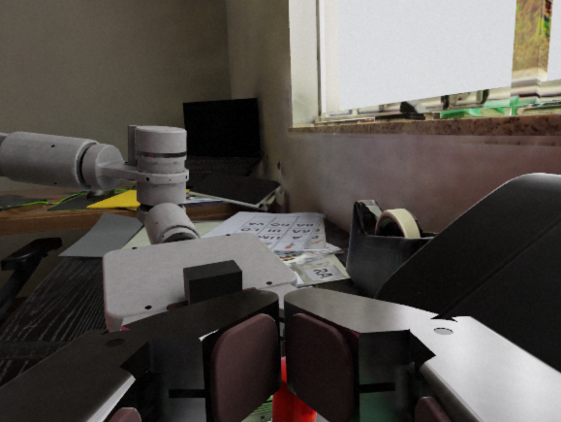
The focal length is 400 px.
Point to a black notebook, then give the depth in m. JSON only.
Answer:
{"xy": [234, 189], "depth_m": 1.278}

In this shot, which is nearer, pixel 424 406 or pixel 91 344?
pixel 424 406

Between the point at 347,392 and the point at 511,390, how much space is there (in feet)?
0.158

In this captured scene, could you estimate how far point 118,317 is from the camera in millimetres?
288

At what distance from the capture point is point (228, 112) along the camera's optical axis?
1.711m

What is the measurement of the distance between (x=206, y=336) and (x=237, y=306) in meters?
0.025

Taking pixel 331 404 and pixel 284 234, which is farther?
pixel 284 234

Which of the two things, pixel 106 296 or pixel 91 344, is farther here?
pixel 106 296

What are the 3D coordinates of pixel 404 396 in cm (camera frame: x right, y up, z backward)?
(3.5, -5.3, -11.3)

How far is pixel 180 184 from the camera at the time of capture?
546 millimetres

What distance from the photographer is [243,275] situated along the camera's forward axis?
1.138 ft

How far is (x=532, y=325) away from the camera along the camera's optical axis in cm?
19.5

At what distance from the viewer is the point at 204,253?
1.281 ft

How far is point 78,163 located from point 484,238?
507 mm

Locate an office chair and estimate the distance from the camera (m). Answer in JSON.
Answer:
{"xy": [26, 256], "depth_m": 1.113}

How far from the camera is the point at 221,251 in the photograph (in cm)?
39.5

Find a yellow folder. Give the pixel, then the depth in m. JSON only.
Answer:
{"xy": [127, 198], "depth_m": 1.297}

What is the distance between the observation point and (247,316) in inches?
5.13

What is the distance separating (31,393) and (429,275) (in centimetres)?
23.9

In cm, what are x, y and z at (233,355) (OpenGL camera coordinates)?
(-1.4, -4.3, -12.1)
